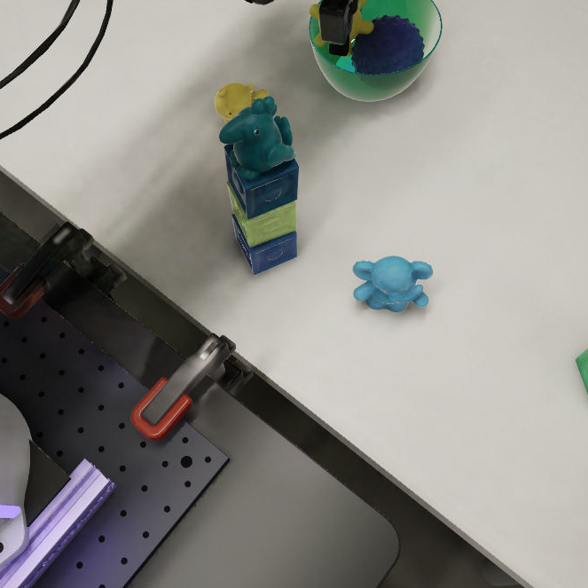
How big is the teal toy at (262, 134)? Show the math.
Physical size ≈ 6.2 cm
Endpoints: (230, 153), (288, 121)
Size in pixels = √((288 - 230)² + (153 - 121)²) = 66 px
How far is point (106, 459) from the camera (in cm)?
56.7
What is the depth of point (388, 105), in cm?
83.5
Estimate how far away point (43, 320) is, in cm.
62.7
